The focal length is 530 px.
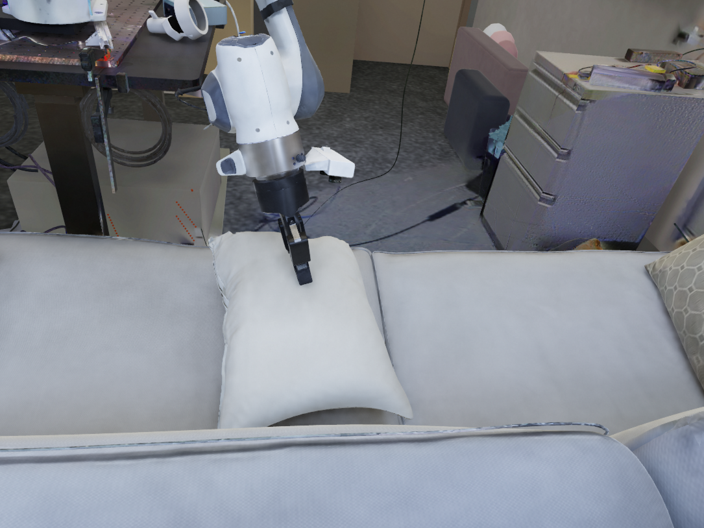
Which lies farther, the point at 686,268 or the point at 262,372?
the point at 686,268

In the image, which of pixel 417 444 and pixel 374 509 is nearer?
pixel 374 509

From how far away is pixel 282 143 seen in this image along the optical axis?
0.707m

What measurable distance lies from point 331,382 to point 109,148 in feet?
2.084

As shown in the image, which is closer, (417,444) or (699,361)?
(417,444)

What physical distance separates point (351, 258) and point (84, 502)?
0.729 meters

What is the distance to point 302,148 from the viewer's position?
74.0 centimetres

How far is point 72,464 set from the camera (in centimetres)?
27.4

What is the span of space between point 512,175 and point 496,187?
0.130m

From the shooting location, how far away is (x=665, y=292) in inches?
42.27

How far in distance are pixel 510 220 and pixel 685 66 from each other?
69.0 centimetres

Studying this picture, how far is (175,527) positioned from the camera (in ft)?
0.814

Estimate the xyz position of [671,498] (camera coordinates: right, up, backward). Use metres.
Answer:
(0.194, -0.143, -0.318)

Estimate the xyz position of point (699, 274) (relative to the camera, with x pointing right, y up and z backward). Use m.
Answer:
(0.649, -0.020, -0.981)

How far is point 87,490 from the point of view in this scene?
260 mm

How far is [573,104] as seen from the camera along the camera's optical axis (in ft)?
5.030

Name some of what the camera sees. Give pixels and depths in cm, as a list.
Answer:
- filing cabinet drawer (503, 198): 194.1 cm
- purple-grey box (640, 78): 147.8 cm

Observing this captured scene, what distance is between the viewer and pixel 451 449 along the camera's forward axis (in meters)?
0.292
